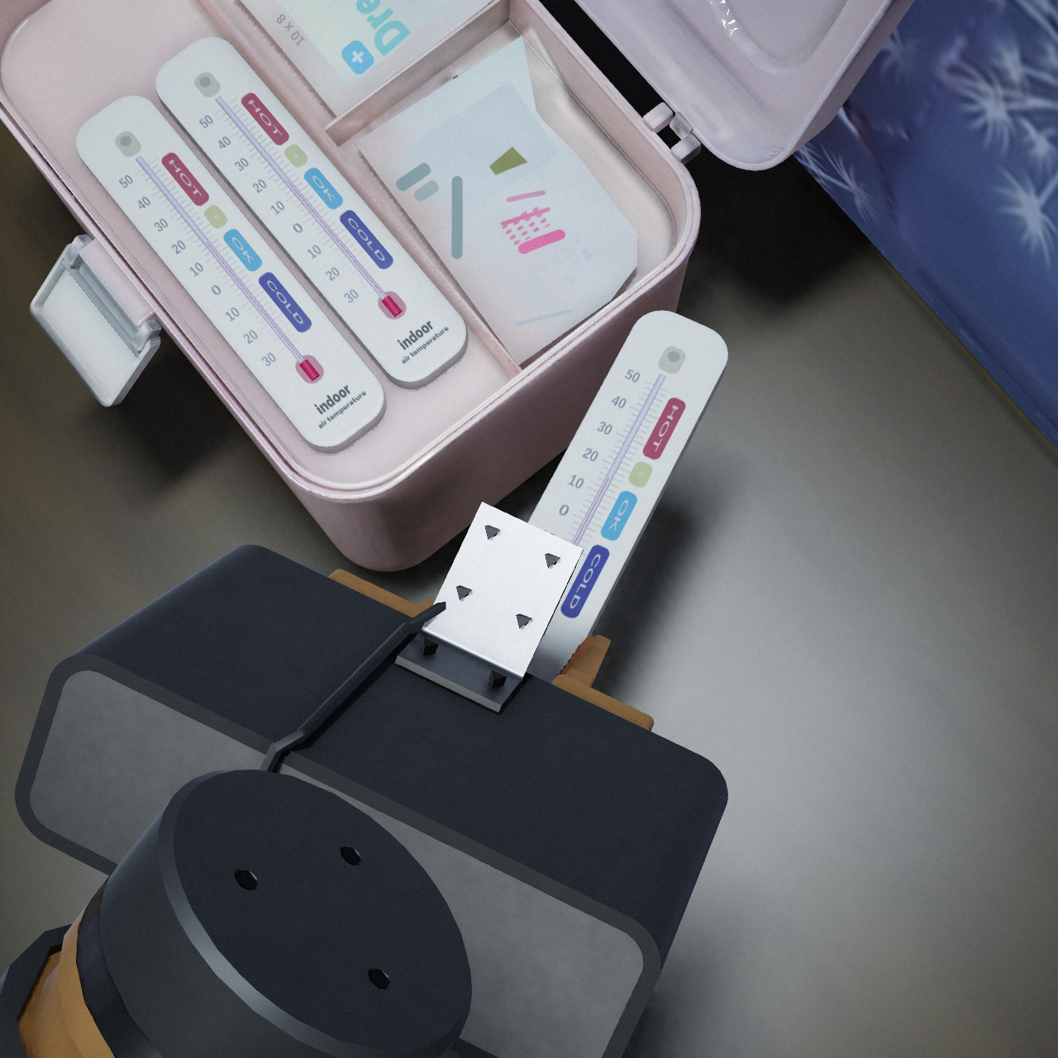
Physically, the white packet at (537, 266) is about 9 centimetres in length.
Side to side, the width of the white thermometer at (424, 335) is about 3 centimetres.
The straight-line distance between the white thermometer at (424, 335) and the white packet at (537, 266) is 4 centimetres.
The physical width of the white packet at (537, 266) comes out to 6 centimetres.
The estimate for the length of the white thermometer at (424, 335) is 14 centimetres.
